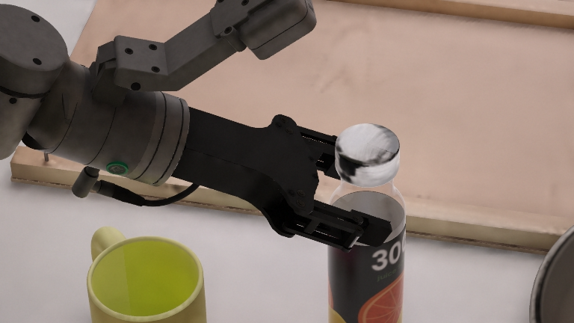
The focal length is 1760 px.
Along the viewing direction, how far away is the spot at (339, 40) in m? Reply in plain English.
The estimated depth of the spot at (339, 40) from the camera is 1.50 m.
I'd like to know how much farther the spot at (158, 20) is than the spot at (185, 132) from where the camera is. Report lengths in m. Reply in plain English.
The spot at (158, 20) sits deeper in the scene than the spot at (185, 132), by 0.45 m.
From the camera's point of view, is the spot at (285, 73) more than 0.7 m away? (yes/no)
Yes
Work out whether the spot at (515, 116) or the spot at (199, 67) is the more distant one. Reply in plain English.
In terms of distance to the camera, between the spot at (515, 116) and the spot at (199, 67) the larger belongs to the spot at (515, 116).
